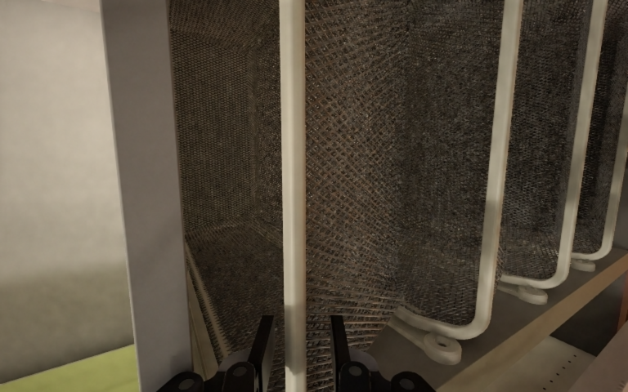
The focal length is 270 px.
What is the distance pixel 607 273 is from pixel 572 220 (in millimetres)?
243

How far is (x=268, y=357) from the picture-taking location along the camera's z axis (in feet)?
0.43

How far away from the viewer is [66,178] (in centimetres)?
52.4

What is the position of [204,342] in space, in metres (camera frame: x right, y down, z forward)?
(-0.096, 0.128, 0.231)

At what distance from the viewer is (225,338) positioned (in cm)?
23.7

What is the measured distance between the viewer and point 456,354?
0.769 ft

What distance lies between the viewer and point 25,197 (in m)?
0.50

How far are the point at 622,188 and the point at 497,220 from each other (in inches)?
21.70

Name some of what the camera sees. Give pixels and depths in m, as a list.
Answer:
- basket (298,242): 0.125 m

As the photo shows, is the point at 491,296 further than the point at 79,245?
No

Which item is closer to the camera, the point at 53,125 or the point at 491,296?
the point at 491,296

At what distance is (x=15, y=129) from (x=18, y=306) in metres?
0.34

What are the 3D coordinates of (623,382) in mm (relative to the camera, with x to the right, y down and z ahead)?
(398, 240, 341)

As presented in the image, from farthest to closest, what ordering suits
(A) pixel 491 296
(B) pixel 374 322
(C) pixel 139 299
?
(A) pixel 491 296 → (B) pixel 374 322 → (C) pixel 139 299

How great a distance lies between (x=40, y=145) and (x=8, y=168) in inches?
2.46

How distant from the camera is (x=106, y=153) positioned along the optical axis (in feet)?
1.81

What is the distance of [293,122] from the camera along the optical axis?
116mm

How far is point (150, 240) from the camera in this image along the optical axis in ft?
0.31
